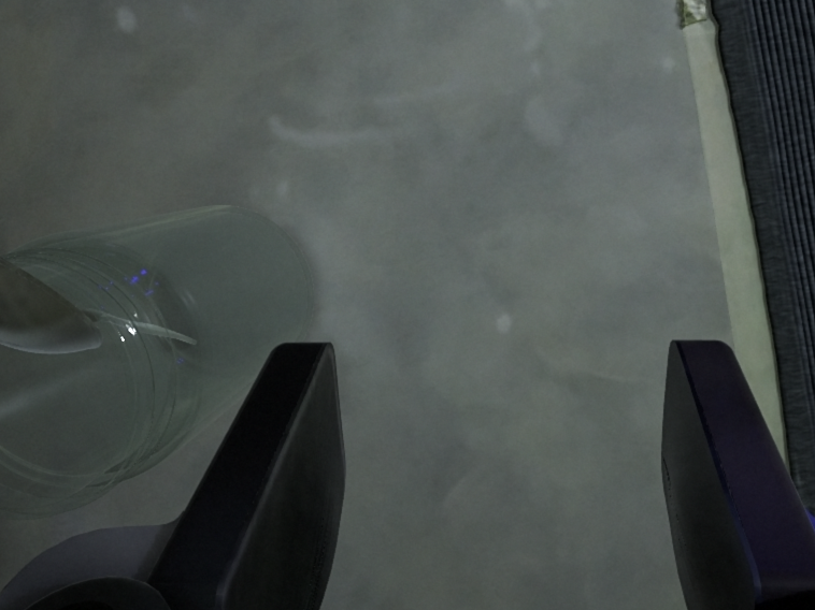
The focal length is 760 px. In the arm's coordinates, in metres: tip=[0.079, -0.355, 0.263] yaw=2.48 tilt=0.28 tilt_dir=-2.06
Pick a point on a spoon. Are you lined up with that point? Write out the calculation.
Spoon: at (11, 323)
Where the gripper would land: (539, 223)
Offset right in the picture ≈ -0.116 m
Offset up in the picture ≈ -0.007 m
Picture right, in the arm's axes = (cos(yaw), sin(yaw)) = (cos(2.48), sin(2.48)) = (-0.789, 0.614)
Picture up, in the arm's axes = (-sin(yaw), cos(yaw)) = (-0.614, -0.789)
Move = offset right * picture right + offset up * picture up = -0.116 * (-0.789, 0.614) + (-0.007) * (-0.614, -0.789) = (0.096, -0.066) m
Goal = tip + move = (0.079, -0.355) + (0.096, -0.066) = (0.175, -0.421) m
Distance to move = sqrt(0.096^2 + (-0.066)^2) = 0.116 m
Lined up (within 0.02 m)? 0.116 >= 0.02, so no
